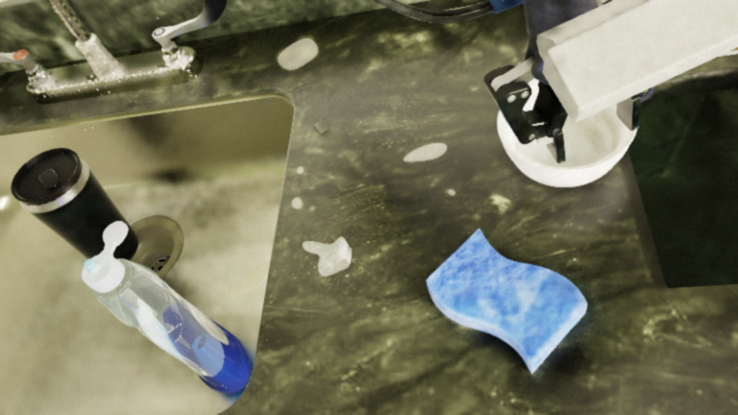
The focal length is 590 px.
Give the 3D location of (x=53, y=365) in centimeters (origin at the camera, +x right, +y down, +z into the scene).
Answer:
(-39.1, 19.6, 72.7)

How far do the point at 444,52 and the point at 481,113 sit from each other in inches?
4.36

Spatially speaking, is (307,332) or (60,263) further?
(60,263)

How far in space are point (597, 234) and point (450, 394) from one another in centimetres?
18.6

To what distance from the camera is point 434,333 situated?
0.48m

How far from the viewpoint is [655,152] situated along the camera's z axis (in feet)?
2.46

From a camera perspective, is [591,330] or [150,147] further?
[150,147]

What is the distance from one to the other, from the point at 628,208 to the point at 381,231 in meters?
0.22

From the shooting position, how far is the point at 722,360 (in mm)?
422

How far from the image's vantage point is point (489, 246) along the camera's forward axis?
0.50 metres

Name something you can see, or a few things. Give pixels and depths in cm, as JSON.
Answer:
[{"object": "faucet handle", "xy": [214, 10], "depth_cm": 70.8}, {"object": "faucet spout", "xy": [61, 6], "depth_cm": 69.3}, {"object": "bottle", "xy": [140, 308], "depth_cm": 50.0}, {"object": "blue sponge", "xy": [469, 277], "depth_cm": 48.5}]

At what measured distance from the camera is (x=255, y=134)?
0.78m

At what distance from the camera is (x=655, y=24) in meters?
0.28

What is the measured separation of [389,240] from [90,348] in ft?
1.43

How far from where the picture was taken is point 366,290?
0.52m

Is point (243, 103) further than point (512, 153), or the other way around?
point (243, 103)

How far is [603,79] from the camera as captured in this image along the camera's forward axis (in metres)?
0.28

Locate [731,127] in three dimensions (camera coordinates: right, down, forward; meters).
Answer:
(0.439, -0.097, 0.709)
